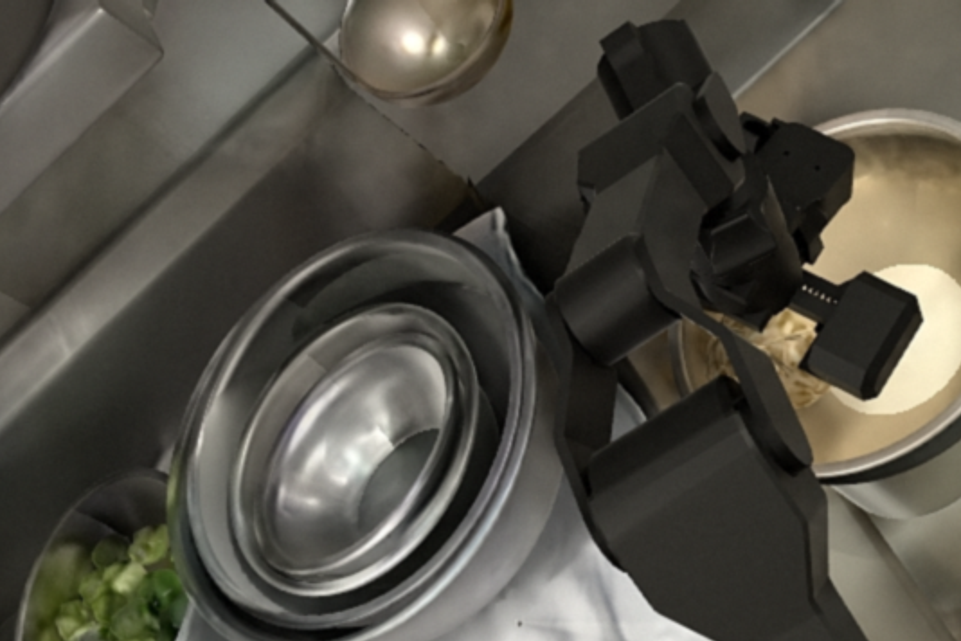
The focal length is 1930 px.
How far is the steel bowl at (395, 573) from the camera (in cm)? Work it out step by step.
Actual size ≈ 17.6 cm
Edges: (252, 565), (467, 349)
Size in pixels = sqrt((467 - 252)^2 + (565 - 349)^2) = 305 px
Distance from the camera = focal length * actual size / size in pixels = 1930 * 17.6 / 305 = 111.4 cm
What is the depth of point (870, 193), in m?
1.220
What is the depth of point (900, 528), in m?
1.343
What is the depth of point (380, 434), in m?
1.157
